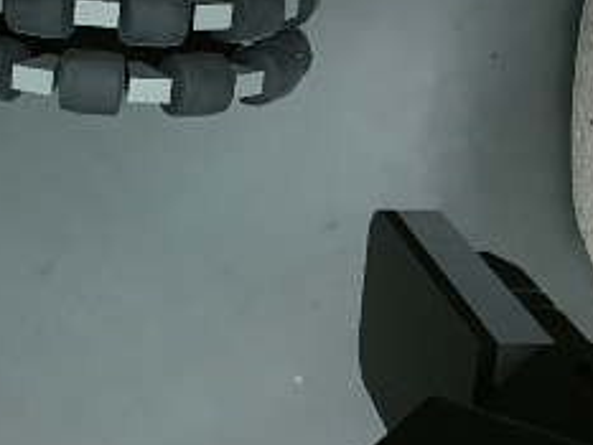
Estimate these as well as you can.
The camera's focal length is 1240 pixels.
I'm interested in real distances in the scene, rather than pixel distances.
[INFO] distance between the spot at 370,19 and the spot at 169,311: 15.7 centimetres
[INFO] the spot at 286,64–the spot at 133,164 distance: 14.9 centimetres
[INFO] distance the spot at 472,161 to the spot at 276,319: 11.2 centimetres
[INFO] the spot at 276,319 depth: 58.2 centimetres
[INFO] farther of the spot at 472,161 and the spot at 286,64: the spot at 472,161
